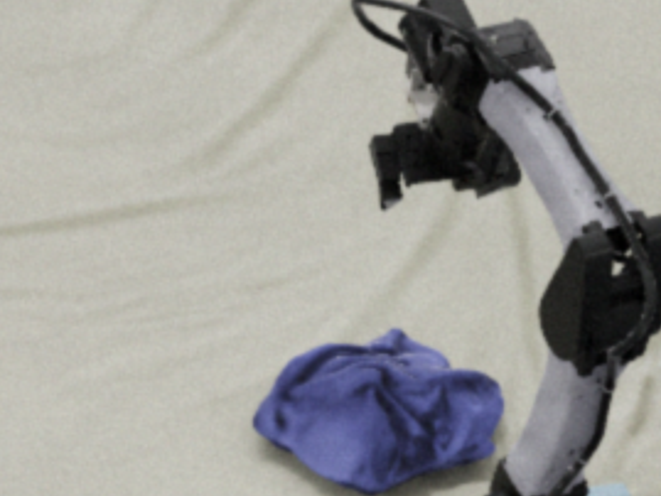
Length of the straight line joining the blue shirt at (318, 418) and point (485, 263)?
A. 0.14 m B. 0.24 m C. 0.42 m
=> C
How far into the scene is the blue shirt at (318, 418), counting from the camera?
A. 1.13 m B. 2.40 m
=> B
Depth to point (480, 131), please.
A. 6.22 m B. 4.33 m C. 2.10 m D. 3.02 m
=> C
